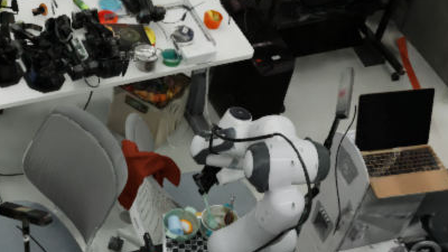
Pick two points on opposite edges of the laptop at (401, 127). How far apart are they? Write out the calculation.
Actual span: about 37.0 cm
Opposite edges: (397, 90), (410, 194)
Apparent span = sqrt((410 - 397)^2 + (194 - 90)^2) = 105 px
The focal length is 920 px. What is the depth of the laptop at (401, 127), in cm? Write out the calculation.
Distance from the camera = focal length * actual span / apparent span = 920 * 37.0 / 105 = 324.2 cm
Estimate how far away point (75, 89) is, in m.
3.614
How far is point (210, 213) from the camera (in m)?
2.943
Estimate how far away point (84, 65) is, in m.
3.572
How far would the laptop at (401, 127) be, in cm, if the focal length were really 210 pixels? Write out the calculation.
Distance from the camera = focal length * actual span / apparent span = 210 * 37.0 / 105 = 74.0 cm
